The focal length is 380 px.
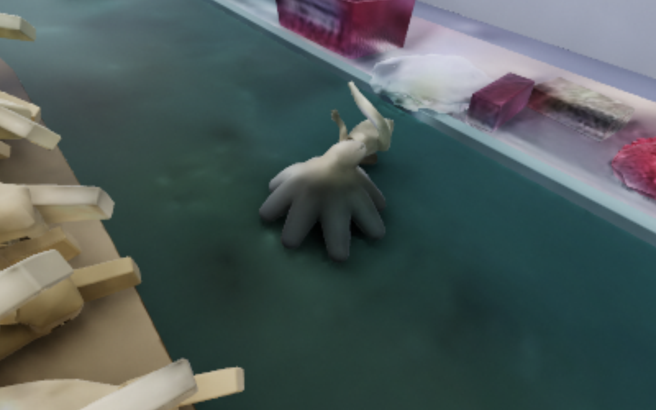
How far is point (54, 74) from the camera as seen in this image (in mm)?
596

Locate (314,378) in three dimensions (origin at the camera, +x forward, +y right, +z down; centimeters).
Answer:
(26.4, -0.4, 11.3)

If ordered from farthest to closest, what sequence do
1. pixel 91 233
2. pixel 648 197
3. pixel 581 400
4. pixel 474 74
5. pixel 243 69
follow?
pixel 243 69 → pixel 474 74 → pixel 648 197 → pixel 91 233 → pixel 581 400

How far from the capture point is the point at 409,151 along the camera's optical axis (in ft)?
1.537

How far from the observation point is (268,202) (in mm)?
357

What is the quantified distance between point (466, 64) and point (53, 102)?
584 millimetres

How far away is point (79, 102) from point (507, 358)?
0.576m

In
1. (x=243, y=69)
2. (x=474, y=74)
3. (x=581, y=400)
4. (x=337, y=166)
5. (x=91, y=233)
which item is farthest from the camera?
(x=243, y=69)

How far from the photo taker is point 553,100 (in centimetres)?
51.5

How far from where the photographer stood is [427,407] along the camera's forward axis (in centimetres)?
24.6

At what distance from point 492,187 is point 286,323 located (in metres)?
0.276

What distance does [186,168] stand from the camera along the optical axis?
1.426ft

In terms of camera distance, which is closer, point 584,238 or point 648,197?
point 584,238

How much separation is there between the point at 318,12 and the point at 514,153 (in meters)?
0.450

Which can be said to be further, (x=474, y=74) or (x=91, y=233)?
(x=474, y=74)

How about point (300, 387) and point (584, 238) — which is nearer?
point (300, 387)

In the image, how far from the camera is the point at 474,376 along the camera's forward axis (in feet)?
0.850

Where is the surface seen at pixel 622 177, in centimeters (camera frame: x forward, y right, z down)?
(40.9, 36.4, -3.4)

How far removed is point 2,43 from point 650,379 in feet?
3.079

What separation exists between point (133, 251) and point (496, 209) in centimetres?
34.6

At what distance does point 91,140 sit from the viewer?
471 millimetres

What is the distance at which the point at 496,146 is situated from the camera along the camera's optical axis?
0.456 meters

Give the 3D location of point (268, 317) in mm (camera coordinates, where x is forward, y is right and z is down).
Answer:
(298, -38, 81)
